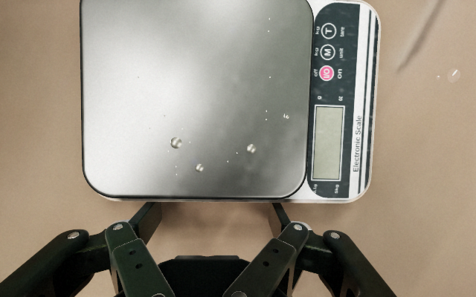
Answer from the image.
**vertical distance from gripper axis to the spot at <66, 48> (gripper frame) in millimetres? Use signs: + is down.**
-124

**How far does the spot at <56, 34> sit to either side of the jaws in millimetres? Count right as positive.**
-119

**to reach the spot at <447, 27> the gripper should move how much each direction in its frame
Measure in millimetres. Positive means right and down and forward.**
(196, -147, 14)

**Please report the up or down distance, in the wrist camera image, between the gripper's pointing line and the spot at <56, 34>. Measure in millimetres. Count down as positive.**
-134

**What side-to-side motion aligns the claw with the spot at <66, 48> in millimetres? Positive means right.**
-112

